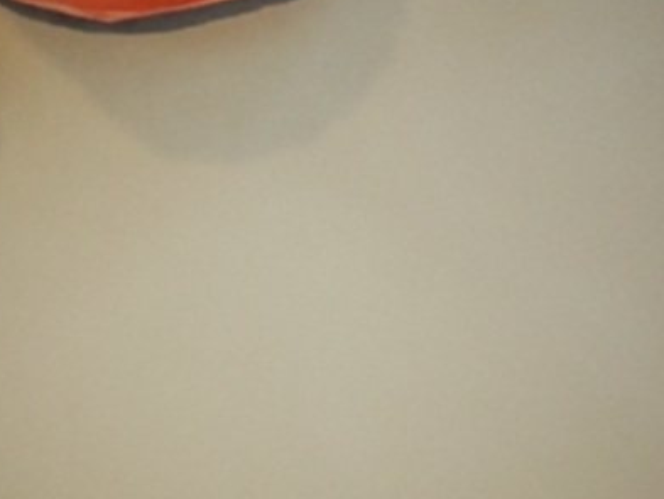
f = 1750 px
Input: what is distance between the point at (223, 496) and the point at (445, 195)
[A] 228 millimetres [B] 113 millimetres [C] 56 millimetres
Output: [A] 228 millimetres
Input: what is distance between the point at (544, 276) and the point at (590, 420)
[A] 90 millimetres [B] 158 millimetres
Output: [A] 90 millimetres
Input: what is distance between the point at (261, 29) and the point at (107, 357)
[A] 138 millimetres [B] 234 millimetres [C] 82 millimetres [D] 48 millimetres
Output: [B] 234 millimetres
